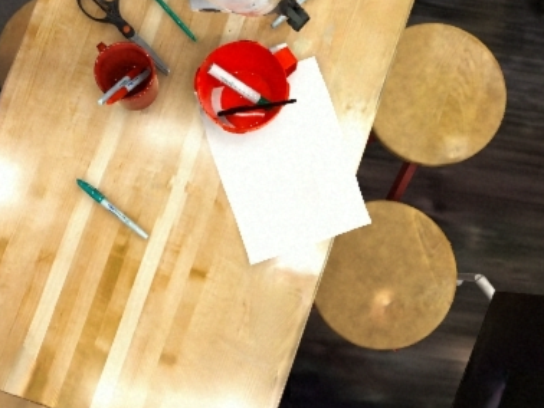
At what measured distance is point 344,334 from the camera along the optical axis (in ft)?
3.970

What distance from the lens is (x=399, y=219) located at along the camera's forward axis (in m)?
1.241

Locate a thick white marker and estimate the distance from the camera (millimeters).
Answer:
(242, 86), 877 millimeters

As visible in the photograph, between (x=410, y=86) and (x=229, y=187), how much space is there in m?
0.586

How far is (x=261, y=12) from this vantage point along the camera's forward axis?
2.344 feet

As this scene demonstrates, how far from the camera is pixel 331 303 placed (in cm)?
121.6

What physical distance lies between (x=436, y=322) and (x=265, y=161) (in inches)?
23.16

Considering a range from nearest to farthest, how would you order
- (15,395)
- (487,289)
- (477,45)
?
(15,395) < (477,45) < (487,289)

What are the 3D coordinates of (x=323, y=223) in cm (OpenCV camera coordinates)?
(8.3, 3.2, 90.4)

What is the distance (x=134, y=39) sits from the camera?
0.914m

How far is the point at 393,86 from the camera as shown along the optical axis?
127.2 centimetres

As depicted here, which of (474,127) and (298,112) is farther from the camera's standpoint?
(474,127)

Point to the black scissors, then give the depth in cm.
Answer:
(124,26), 91.1 cm

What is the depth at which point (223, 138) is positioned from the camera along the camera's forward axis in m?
0.909

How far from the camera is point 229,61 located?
2.931ft

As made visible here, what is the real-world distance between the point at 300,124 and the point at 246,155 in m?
0.102

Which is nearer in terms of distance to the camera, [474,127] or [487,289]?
[474,127]

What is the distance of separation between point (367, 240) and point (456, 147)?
0.967 ft

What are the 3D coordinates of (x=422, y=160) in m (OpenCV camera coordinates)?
(0.339, -0.098, 1.257)
